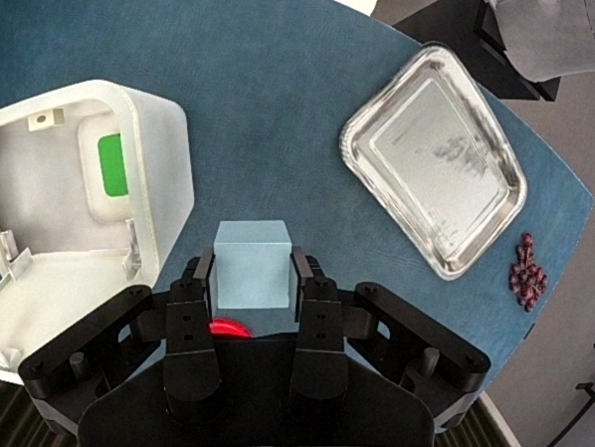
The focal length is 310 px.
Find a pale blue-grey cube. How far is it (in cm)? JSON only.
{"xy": [249, 272], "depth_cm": 14.7}
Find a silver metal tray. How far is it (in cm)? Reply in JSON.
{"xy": [473, 175], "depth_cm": 32.8}
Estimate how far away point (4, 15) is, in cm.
23.8
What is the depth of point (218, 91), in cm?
29.8
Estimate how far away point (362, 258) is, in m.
0.370
